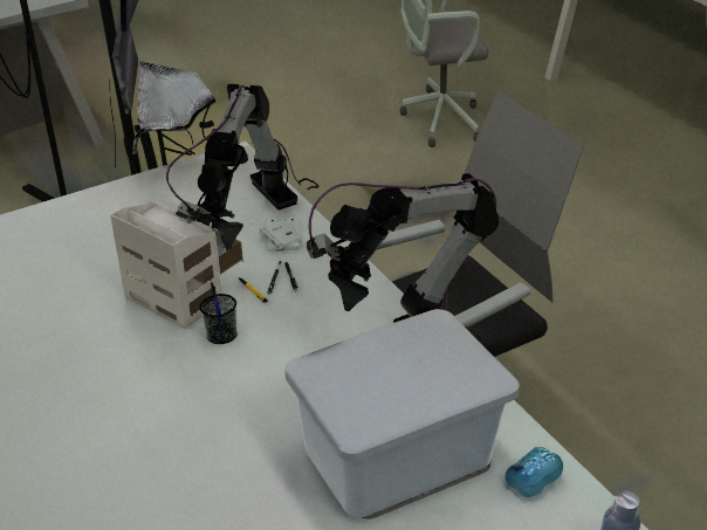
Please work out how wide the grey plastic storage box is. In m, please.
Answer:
0.47 metres
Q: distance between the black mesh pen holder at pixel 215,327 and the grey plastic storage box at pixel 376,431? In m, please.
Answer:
About 0.72 metres.
